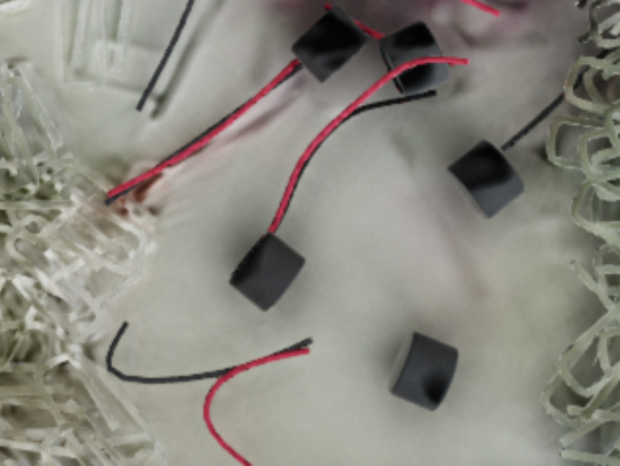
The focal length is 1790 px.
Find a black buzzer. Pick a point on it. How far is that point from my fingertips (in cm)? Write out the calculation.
Where the fingertips would meet: pixel (205, 291), depth ≈ 13.3 cm
Black buzzer: pixel (478, 169), depth ≈ 30.4 cm
Ahead = object depth - fingertip depth = 30.4 - 13.3 = 17.1 cm
Right of the fingertips ≈ 4.6 cm
Down from the fingertips ≈ 0.3 cm
Distance = sqrt(ahead^2 + right^2 + down^2) = sqrt(17.1^2 + 4.6^2 + 0.3^2) = 17.7 cm
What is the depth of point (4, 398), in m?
0.307
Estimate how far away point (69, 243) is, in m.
0.309
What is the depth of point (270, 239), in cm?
30.4
